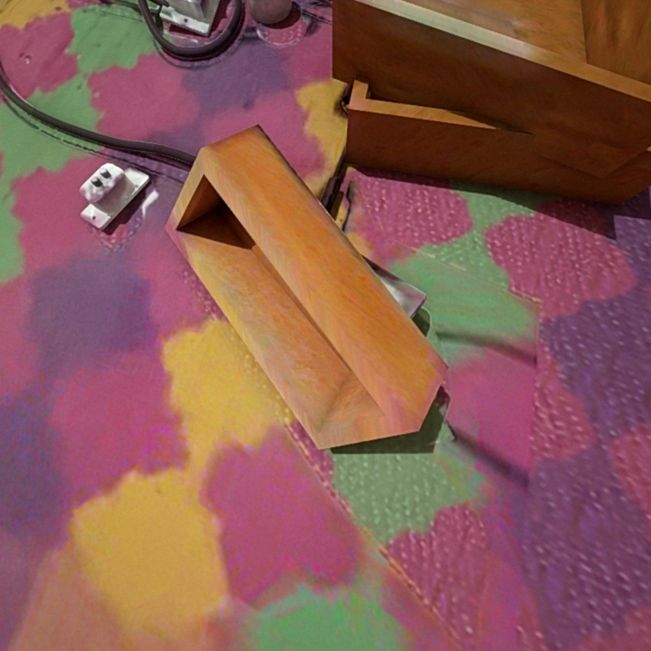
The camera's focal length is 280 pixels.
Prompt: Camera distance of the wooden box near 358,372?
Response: approximately 4.9 inches

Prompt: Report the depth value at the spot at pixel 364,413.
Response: approximately 5.3 inches

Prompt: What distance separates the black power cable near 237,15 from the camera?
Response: approximately 9.8 inches

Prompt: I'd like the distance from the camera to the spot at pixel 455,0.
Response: approximately 7.5 inches

